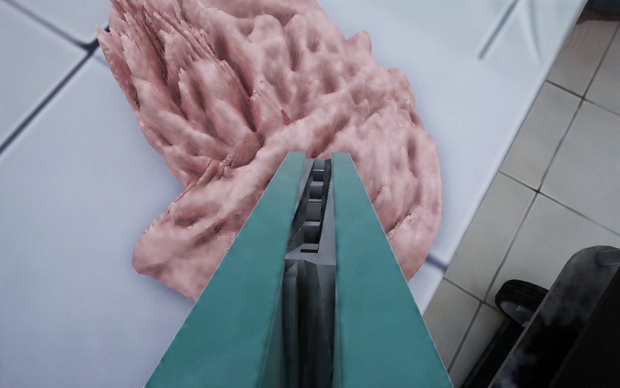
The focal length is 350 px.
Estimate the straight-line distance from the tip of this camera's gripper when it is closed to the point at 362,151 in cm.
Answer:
1.8

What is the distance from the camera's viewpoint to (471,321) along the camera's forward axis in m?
0.755

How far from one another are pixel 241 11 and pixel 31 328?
0.113 m

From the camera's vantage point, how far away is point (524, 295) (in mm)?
620

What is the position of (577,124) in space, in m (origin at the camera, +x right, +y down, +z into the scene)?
(0.679, -0.176, 0.876)

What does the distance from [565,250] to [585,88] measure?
17.40 inches

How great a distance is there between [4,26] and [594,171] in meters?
1.076

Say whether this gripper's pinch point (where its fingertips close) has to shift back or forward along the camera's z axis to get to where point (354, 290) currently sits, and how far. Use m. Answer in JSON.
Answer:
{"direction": "back", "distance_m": 0.048}

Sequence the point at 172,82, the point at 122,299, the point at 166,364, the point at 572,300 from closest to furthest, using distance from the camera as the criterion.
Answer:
the point at 166,364
the point at 172,82
the point at 122,299
the point at 572,300

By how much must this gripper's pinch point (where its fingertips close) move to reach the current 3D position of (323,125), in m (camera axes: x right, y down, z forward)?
(0.002, -0.019, 0.005)

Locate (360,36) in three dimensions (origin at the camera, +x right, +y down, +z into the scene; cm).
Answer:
(1.4, -4.3, 9.5)

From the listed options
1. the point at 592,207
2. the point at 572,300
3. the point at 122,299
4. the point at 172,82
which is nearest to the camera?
the point at 172,82

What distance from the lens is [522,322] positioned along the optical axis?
71.5 centimetres

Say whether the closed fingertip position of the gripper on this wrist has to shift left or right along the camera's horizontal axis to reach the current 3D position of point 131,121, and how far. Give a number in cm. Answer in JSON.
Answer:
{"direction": "left", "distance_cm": 6.7}

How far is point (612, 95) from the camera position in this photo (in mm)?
896

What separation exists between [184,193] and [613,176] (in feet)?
3.524

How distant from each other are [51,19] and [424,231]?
16.4 centimetres

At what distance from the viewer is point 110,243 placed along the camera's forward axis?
0.113m

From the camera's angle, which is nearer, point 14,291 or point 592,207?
point 14,291

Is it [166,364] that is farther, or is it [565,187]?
[565,187]

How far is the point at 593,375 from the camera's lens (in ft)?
1.234

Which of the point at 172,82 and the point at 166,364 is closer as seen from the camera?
the point at 166,364

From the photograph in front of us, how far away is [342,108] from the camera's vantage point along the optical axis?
8.8 centimetres

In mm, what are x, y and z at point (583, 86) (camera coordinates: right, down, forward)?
(717, -282, 906)

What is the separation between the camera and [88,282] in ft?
0.361

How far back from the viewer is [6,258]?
113 millimetres

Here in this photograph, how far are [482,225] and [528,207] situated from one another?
12.1 centimetres
